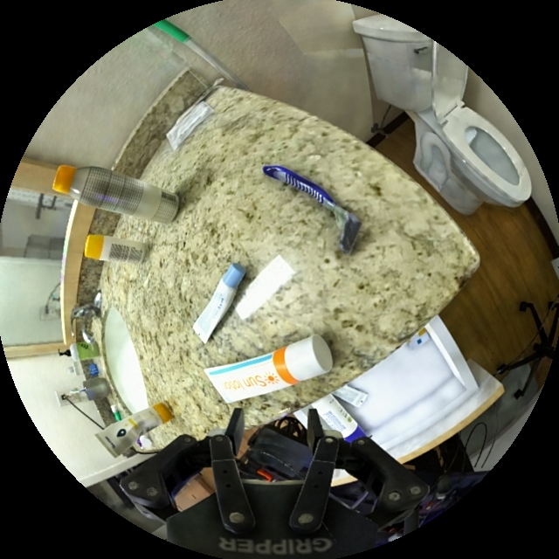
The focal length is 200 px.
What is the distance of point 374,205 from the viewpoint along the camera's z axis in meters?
0.152

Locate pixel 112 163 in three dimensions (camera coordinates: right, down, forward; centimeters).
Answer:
(-38.0, -26.3, 27.4)

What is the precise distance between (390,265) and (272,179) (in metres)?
0.147

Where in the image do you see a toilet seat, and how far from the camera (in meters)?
(452, 140), 0.370 meters

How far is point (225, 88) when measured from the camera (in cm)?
24.5

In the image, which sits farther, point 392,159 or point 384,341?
point 392,159

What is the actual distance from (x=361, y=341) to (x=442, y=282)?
89 mm

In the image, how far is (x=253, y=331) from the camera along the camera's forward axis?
199mm

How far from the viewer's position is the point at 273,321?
190 mm

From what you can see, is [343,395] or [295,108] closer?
[295,108]

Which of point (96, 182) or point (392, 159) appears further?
point (392, 159)

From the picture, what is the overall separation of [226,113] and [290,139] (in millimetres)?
158

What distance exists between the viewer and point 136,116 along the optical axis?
23.0 cm

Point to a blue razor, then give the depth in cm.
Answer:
(351, 223), 12.9 cm

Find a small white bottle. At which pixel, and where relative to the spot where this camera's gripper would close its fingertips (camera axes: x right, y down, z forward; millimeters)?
(136, 253), offset (-249, -156, 151)

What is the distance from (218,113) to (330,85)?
48.6cm

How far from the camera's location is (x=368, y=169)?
15.3 cm

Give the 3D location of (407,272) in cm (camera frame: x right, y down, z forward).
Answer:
(10.7, -0.6, 14.0)

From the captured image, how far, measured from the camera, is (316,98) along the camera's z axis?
1.455 feet

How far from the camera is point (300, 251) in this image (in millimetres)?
181
